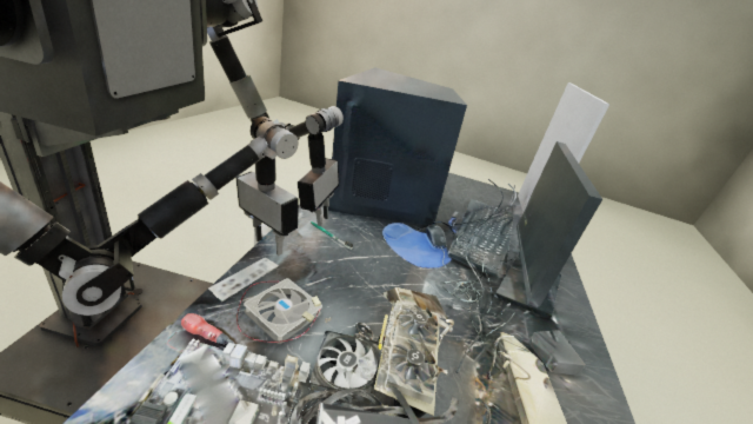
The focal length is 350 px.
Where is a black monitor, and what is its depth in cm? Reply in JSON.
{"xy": [572, 196], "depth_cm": 76.1}
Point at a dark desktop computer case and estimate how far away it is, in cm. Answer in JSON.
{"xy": [374, 136], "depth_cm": 104.0}
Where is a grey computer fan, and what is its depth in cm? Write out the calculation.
Position in the image: (282, 307)
Opposite edges: (259, 326), (304, 292)
Apparent size = √((304 − 259)² + (326 − 292)²) = 56 px
Real size ≈ 12.1 cm
Depth = focal length × real size / apparent size = 350 × 12.1 / 56 = 75.6 cm
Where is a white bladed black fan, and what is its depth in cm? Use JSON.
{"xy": [348, 365], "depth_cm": 66.0}
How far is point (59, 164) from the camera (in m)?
0.799
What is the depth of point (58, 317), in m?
1.027
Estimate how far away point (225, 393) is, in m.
0.590
